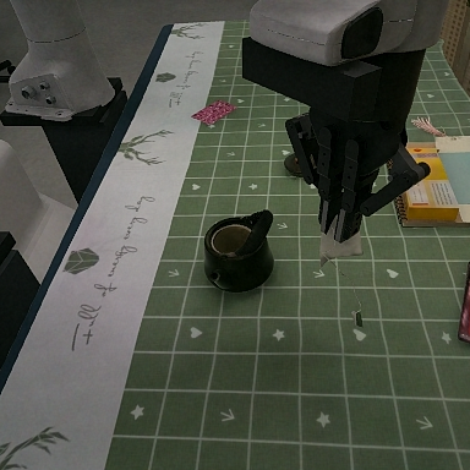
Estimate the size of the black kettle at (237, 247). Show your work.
Physical size: about 10.0 cm
Edges: (237, 216), (239, 292)
Size in pixels = sqrt((239 - 237)^2 + (292 - 216)^2) = 76 px
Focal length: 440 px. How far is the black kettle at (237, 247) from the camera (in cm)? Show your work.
Depth = focal length * physical size / size in pixels = 440 * 10.0 / 76 = 57.9 cm
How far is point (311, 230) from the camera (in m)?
0.643
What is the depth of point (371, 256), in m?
0.601
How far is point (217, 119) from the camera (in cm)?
87.8
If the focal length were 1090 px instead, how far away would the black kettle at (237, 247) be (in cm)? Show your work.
Depth = focal length * physical size / size in pixels = 1090 * 10.0 / 76 = 143.4 cm
